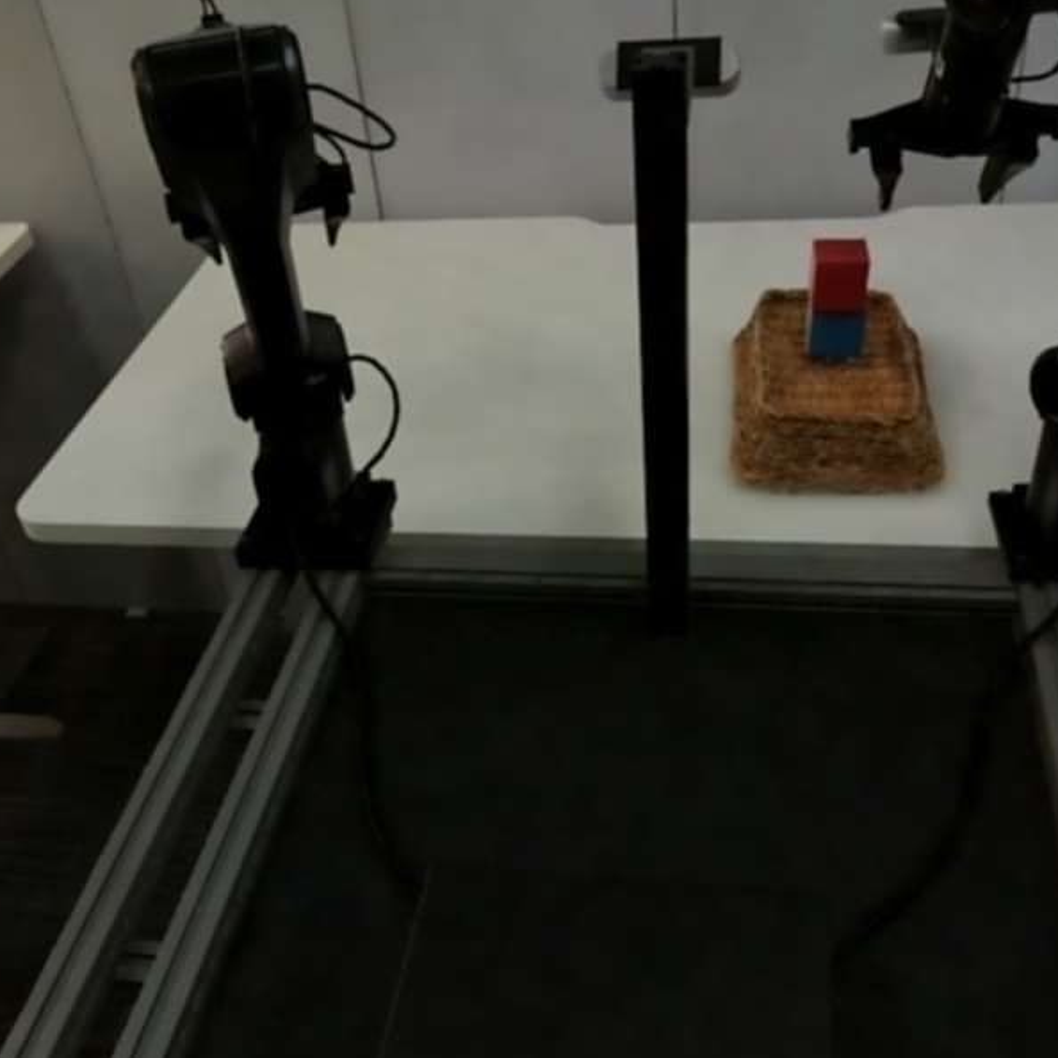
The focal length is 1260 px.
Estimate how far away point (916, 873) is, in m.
0.781
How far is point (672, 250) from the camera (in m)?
0.768
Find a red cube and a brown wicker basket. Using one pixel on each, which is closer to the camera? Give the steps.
Red cube: pixel (838, 285), depth ≈ 114.3 cm
Brown wicker basket: pixel (887, 323), depth ≈ 125.9 cm
Depths: 114.3 < 125.9
Closer: red cube
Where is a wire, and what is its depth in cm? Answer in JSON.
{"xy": [339, 629], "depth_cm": 98.2}
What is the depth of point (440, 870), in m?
0.736
